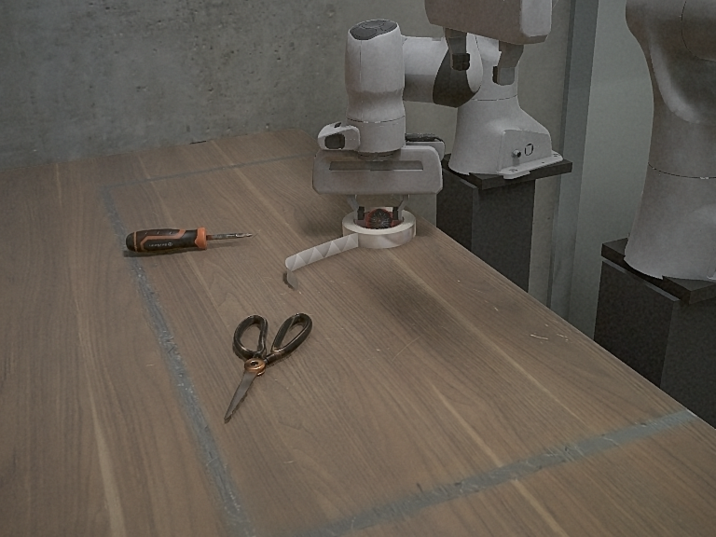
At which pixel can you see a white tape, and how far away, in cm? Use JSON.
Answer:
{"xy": [358, 229], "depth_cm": 116.3}

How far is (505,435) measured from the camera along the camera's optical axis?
739mm

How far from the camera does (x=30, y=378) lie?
0.866 metres

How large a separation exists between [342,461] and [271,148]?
3.517 feet

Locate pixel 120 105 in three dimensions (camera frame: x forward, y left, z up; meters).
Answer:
(1.647, 0.523, 0.359)

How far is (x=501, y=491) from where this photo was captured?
2.195ft

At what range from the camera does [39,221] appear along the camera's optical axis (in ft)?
4.328

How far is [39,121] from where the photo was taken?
5.230 ft

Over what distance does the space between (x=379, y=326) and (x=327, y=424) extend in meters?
0.204

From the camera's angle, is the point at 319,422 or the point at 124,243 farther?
the point at 124,243

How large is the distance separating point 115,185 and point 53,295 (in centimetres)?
47.5

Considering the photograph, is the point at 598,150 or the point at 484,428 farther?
the point at 598,150

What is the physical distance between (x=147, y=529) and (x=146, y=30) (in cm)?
124.5

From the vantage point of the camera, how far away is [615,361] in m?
0.850

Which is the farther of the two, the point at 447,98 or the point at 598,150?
the point at 598,150

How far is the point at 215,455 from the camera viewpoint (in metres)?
0.729

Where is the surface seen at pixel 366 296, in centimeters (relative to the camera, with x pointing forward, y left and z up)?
(101.7, -1.2, -3.7)

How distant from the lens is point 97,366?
88.2 cm
